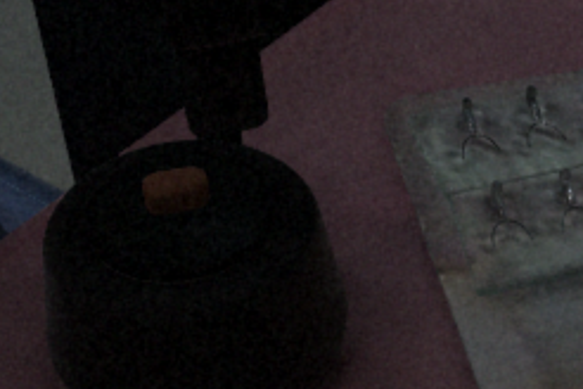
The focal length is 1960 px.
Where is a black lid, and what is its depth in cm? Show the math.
Location: (148, 224)
Endpoints: (85, 215), (274, 215)
Size in the image = 274 − 85 = 189 px
Actual size ≈ 5.9 cm
Depth = focal length × actual size ÷ size in the image = 1960 × 5.9 ÷ 189 = 61.2 cm
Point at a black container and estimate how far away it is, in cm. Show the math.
Location: (171, 340)
Endpoints: (47, 333), (331, 243)
Size in the image = √((331 − 47)² + (333 − 243)²) = 298 px
Actual size ≈ 9.4 cm
Depth = focal length × actual size ÷ size in the image = 1960 × 9.4 ÷ 298 = 61.8 cm
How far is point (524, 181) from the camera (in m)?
0.707
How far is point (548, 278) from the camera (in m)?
0.675
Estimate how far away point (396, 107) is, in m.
0.744
